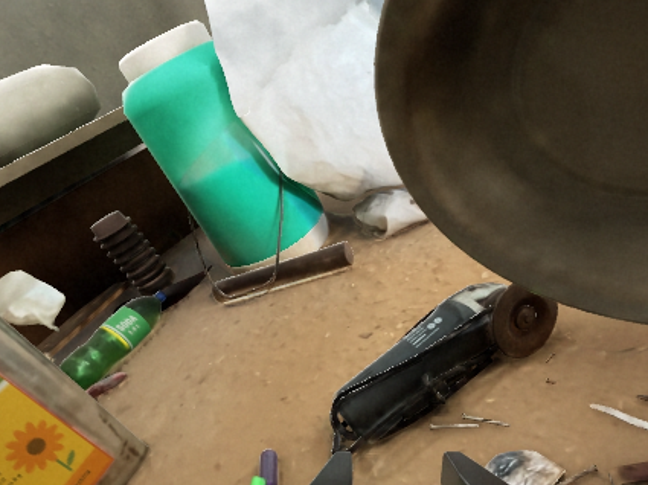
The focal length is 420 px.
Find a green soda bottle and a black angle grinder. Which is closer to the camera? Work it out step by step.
Green soda bottle: pixel (115, 339), depth ≈ 95.9 cm
Black angle grinder: pixel (444, 328), depth ≈ 51.9 cm
Depths: 51.9 < 95.9
Closer to the camera: black angle grinder
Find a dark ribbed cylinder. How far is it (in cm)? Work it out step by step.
Position in the image: (124, 247)
Edge pixels: (118, 265), (148, 241)
Span in pixels = √((148 − 118)² + (265 − 241)²) = 38 px
Actual span ≈ 10.5 cm
Depth = focal length × actual span ÷ span in pixels = 420 × 10.5 ÷ 38 = 116.1 cm
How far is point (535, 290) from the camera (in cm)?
11.9
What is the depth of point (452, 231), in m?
0.119
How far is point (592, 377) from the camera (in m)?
0.464
